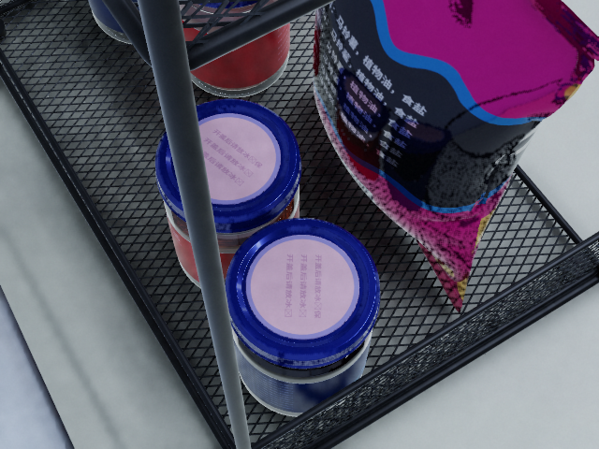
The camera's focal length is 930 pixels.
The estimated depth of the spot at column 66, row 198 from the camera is four hundred sixty-two millimetres.
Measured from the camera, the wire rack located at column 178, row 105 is one hundred thirty-four millimetres away.
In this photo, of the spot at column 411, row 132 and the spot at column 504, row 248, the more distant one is the spot at column 504, row 248.
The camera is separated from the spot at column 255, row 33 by one hundred thirty-eight millimetres.
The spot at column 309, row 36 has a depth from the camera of five hundred three millimetres.
